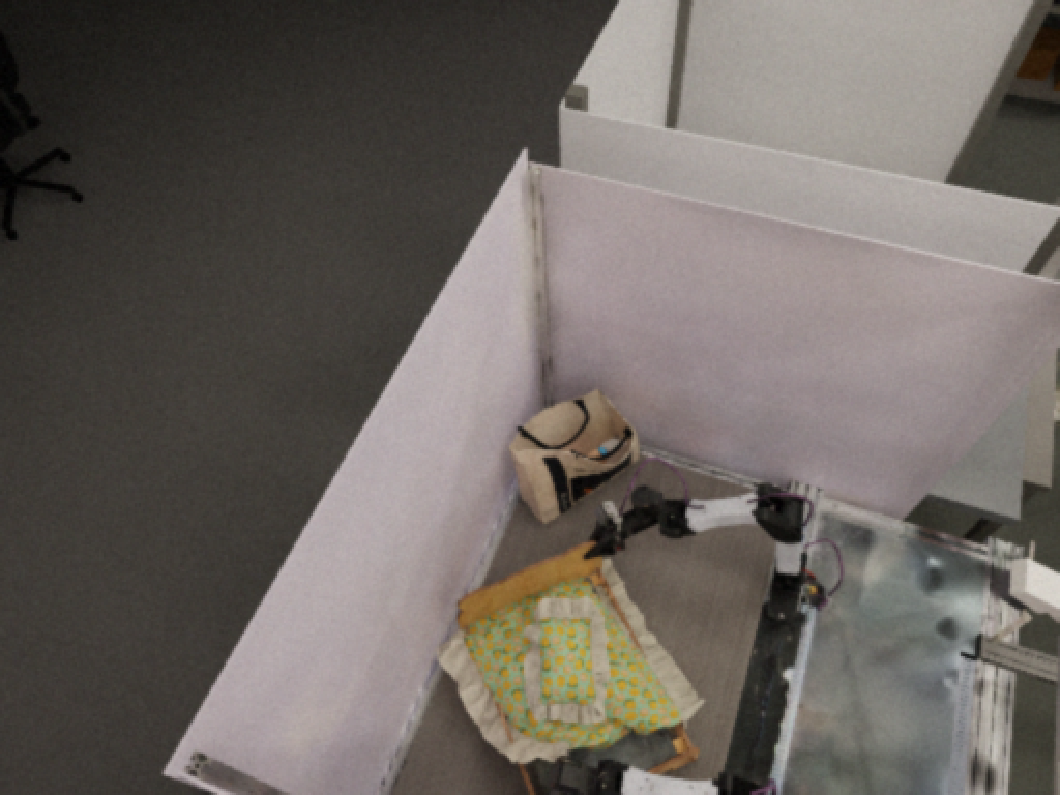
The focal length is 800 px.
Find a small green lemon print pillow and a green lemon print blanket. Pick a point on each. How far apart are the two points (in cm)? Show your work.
Small green lemon print pillow: pixel (568, 673), depth ~ 178.2 cm
Green lemon print blanket: pixel (640, 698), depth ~ 180.8 cm
Offset in the image plane ~ 17.8 cm
Depth offset = 180.8 - 178.2 = 2.6 cm
Total distance = sqrt(offset in the image plane**2 + depth offset**2) = sqrt(17.8**2 + 2.6**2) = 18.0 cm
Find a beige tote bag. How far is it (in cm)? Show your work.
Location: (586, 444)
Edges: (517, 486), (620, 414)
Apparent span = sqrt((620 - 517)**2 + (486 - 414)**2) = 126 px
True span ~ 34.8 cm
Distance from the camera = focal length * true span / apparent span = 800 * 34.8 / 126 = 221.0 cm
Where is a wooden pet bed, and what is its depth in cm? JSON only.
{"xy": [475, 601], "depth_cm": 187.3}
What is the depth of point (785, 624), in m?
2.017
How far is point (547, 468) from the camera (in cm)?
211.4
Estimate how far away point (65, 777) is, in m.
2.624
